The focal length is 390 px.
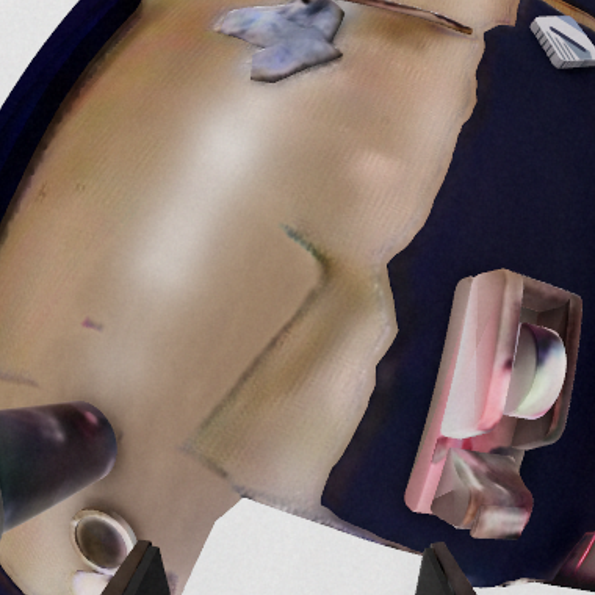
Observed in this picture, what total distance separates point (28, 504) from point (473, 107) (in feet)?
1.227

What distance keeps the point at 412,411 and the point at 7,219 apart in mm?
329

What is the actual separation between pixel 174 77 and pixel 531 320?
1.005ft

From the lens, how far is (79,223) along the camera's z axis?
0.796 feet

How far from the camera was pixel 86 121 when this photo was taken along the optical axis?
0.840 feet

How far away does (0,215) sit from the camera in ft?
0.772

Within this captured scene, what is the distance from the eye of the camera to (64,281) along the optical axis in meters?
0.237

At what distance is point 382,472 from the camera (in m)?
0.213

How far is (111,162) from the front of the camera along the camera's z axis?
0.819ft

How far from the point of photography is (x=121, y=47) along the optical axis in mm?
268

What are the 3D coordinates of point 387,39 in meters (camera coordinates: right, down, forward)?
(0.074, -0.214, 0.266)

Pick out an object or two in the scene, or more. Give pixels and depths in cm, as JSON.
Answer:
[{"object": "small tape roll", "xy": [97, 525], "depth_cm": 20.5}, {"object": "crumpled rag", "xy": [302, 25], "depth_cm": 26.4}]

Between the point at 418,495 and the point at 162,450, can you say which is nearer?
the point at 418,495

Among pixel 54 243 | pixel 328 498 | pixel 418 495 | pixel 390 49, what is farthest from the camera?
pixel 390 49

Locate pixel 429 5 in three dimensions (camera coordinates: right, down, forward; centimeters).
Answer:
(12.2, -27.3, 27.5)

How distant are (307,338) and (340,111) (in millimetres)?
161

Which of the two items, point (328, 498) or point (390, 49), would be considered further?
point (390, 49)

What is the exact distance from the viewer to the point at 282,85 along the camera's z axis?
25.8 cm
